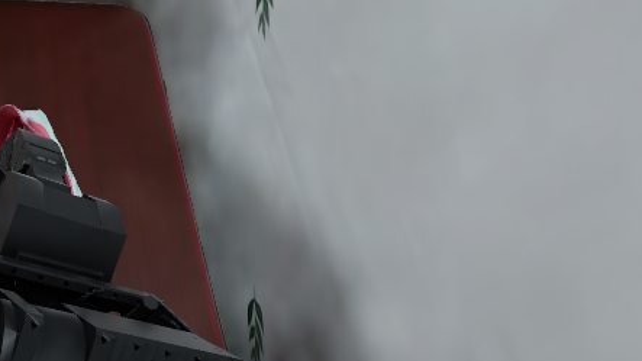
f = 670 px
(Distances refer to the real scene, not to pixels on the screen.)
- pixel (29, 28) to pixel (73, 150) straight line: 18.7 centimeters
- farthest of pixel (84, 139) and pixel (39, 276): Pixel (84, 139)
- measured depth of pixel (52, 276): 26.8 centimeters
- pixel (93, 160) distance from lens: 66.4 centimeters
